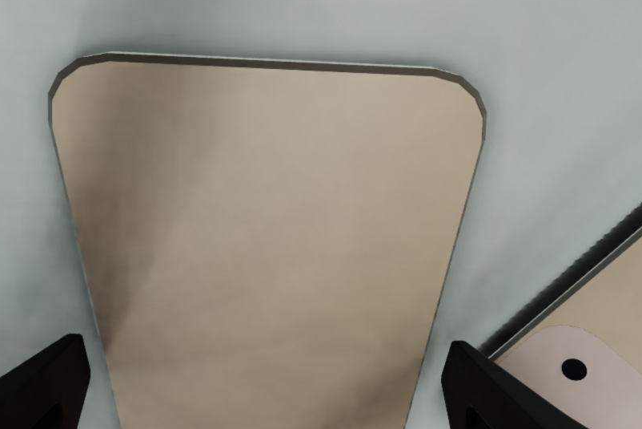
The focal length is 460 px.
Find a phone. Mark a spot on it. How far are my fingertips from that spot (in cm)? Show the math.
Where the fingertips would meet: at (270, 356), depth ≈ 11.2 cm
Phone: at (344, 192), depth ≈ 9.0 cm
Forward = object depth − fingertip depth = 9.0 − 11.2 = -2.2 cm
Right of the fingertips ≈ 1.6 cm
Down from the fingertips ≈ -3.8 cm
Straight-line distance = √(forward² + right² + down²) = √((-2.2)² + 1.6² + (-3.8)²) = 4.7 cm
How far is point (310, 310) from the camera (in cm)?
10.5
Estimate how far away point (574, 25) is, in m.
0.083
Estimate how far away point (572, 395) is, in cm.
11.0
